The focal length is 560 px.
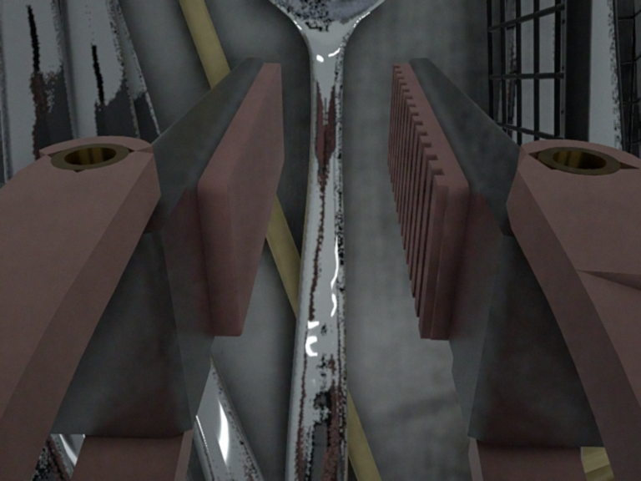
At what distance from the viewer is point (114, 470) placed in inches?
2.03

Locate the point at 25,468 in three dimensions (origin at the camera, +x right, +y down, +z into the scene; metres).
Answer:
(-0.012, 0.009, 0.023)

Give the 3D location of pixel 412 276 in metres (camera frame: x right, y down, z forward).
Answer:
(0.012, 0.005, 0.072)

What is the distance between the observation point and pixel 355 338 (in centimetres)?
14.9

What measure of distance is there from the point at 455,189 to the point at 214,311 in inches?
1.15

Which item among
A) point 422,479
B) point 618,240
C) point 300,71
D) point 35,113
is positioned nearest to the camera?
point 618,240

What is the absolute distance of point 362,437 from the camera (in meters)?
0.148

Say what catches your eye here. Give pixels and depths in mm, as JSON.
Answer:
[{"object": "black wire cutlery basket", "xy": [573, 130], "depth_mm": 92}, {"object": "silver spoon", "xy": [325, 360], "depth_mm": 134}]

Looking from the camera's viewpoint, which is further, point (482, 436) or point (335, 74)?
point (335, 74)

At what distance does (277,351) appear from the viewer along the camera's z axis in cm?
14.2

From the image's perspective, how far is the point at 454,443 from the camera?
0.168 m

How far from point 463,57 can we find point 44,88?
0.316 ft

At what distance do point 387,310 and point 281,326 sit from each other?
0.096 feet

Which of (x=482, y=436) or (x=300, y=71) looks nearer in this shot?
(x=482, y=436)

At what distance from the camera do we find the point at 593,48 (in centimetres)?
13.4

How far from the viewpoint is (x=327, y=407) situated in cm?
13.9

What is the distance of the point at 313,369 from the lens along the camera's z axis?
0.134 m

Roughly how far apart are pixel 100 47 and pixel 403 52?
0.070m
